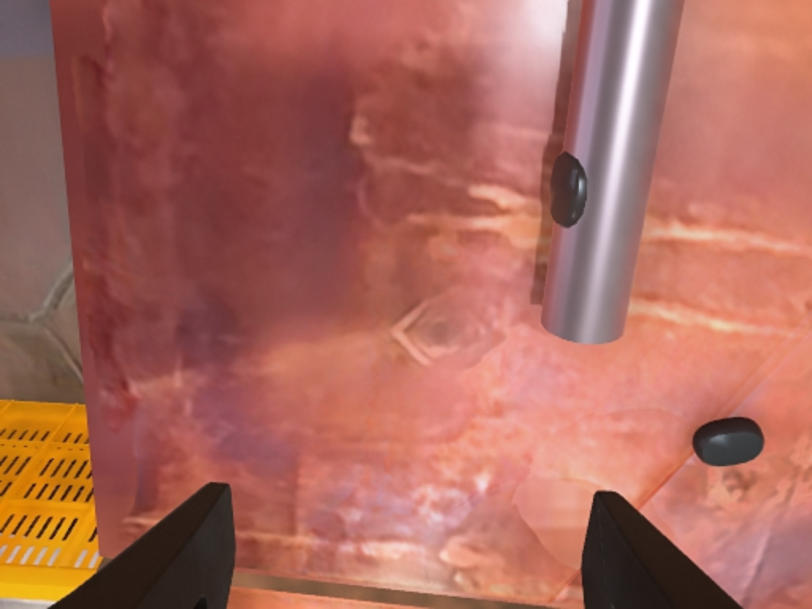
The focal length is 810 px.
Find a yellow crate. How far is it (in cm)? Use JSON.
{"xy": [43, 419], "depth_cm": 102.6}
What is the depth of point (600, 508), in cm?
10.3
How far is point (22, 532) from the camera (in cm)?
84.5
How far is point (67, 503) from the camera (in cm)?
87.7
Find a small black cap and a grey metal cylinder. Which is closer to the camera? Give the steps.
Small black cap: at (746, 432), depth ≈ 24.0 cm
Grey metal cylinder: at (622, 73), depth ≈ 18.1 cm
Compare the depths: 18.1 < 24.0
Closer: grey metal cylinder
